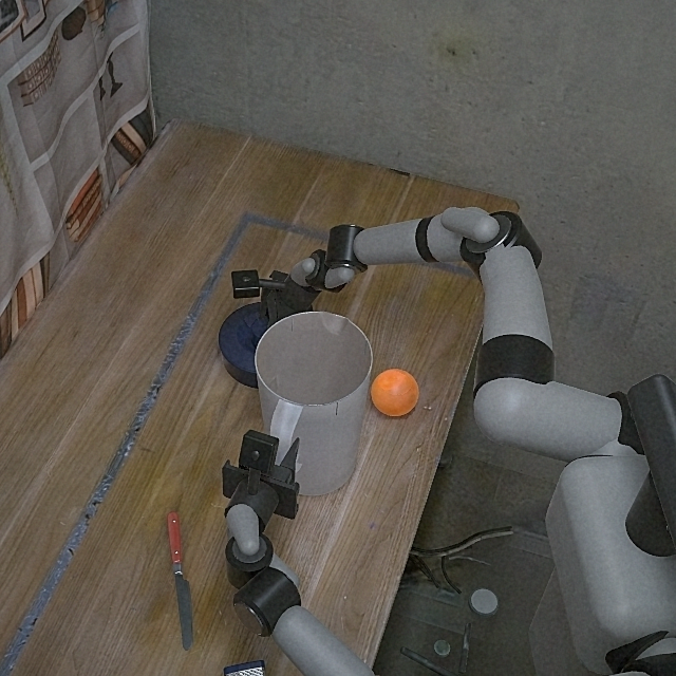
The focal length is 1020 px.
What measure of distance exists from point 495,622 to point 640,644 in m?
1.450

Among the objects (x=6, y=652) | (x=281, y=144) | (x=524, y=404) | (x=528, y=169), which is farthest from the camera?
(x=281, y=144)

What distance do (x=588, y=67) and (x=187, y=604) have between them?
3.583ft

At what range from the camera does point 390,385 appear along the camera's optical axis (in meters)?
1.605

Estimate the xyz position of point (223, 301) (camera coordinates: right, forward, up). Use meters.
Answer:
(-0.202, 1.801, 0.064)

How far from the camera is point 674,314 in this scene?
2065 mm

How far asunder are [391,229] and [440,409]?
0.372m

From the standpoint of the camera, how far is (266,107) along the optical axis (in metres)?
2.033

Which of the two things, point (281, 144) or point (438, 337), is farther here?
point (281, 144)

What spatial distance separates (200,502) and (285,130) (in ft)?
2.786

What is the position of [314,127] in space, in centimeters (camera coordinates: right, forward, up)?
(-4.7, 202.9, 41.8)

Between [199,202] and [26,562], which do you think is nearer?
[26,562]

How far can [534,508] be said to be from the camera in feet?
8.367

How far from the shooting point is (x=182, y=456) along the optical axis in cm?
159.4

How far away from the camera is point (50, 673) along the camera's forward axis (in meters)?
1.370

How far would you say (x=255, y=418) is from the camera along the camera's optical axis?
1644 millimetres

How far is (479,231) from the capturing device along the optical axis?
4.152 feet

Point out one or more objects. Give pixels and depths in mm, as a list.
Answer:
- orange [400,385]: 1605 mm
- table knife [175,538]: 1491 mm
